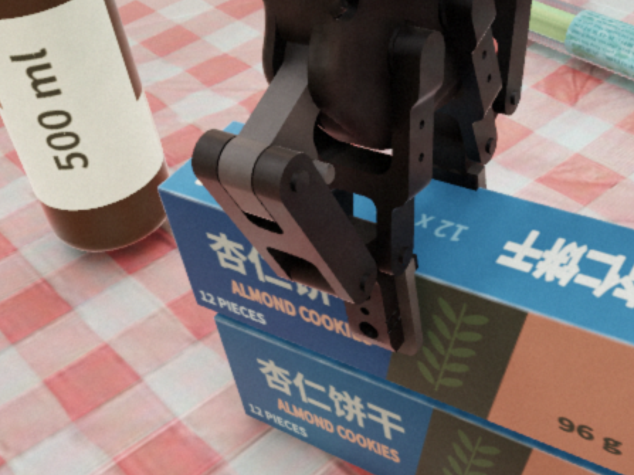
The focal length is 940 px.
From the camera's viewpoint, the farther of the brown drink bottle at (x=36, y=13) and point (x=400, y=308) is the brown drink bottle at (x=36, y=13).
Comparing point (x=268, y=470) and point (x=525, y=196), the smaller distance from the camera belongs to point (x=268, y=470).
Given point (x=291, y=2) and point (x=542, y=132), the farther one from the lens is point (x=542, y=132).
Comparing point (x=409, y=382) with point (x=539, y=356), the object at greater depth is point (x=409, y=382).
